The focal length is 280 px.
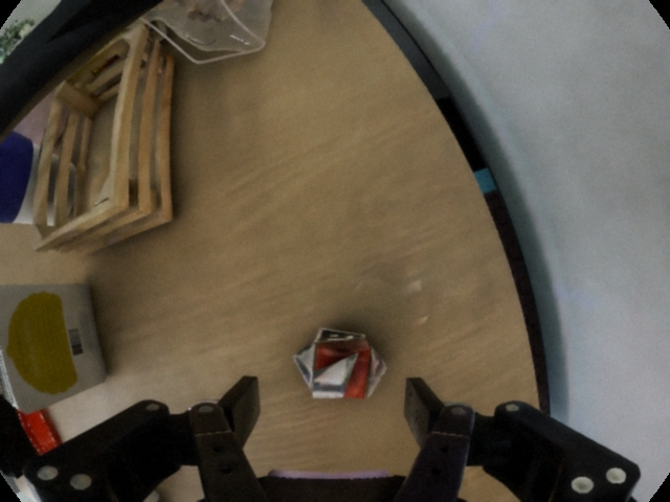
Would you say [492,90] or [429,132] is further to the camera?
[492,90]

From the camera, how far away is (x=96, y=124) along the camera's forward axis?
18.2 cm

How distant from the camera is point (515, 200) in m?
0.239

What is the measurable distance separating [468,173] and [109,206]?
0.733 feet

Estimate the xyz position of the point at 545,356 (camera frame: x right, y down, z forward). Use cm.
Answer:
(24.9, 12.4, 24.4)

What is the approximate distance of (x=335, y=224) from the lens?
17.1 centimetres

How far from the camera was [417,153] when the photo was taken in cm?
17.3

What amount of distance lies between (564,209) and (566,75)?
0.107 m

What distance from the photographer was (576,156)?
5.39 inches

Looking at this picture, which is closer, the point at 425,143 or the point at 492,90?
the point at 425,143

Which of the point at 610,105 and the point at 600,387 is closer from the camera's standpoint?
the point at 610,105

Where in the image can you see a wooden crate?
[119,134]

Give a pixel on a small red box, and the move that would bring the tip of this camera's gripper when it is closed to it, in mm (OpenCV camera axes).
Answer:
(351, 350), offset (9, -19, 13)

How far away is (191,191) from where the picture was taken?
17.6 cm

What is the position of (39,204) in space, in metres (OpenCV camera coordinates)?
(-0.227, -0.036, 0.123)

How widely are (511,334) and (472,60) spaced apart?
0.248 meters

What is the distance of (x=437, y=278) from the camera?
16.7cm

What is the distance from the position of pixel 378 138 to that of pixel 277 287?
11.8cm

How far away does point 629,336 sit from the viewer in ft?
0.374
